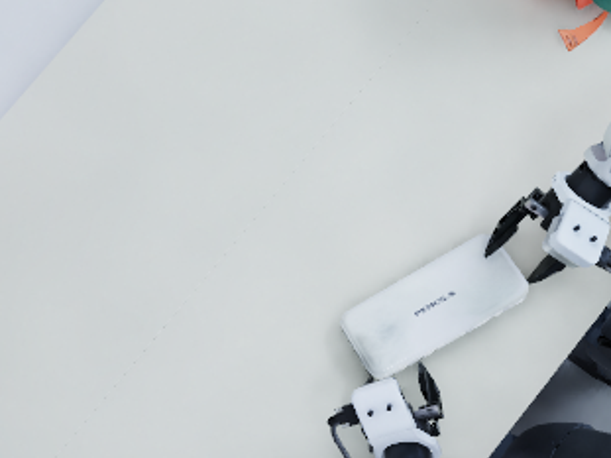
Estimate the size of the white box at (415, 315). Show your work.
Actual span: about 20.2 cm
Opposite edges: (355, 350), (512, 261)
Apparent span = sqrt((512 - 355)^2 + (350 - 261)^2) = 180 px
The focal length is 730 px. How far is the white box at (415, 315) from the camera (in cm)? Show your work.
Distance from the camera = focal length * actual span / apparent span = 730 * 20.2 / 180 = 81.9 cm
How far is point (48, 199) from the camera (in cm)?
99.3
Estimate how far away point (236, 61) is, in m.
0.989
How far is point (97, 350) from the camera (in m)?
0.925
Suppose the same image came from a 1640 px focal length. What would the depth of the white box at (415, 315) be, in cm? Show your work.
Distance from the camera = focal length * actual span / apparent span = 1640 * 20.2 / 180 = 184.0 cm
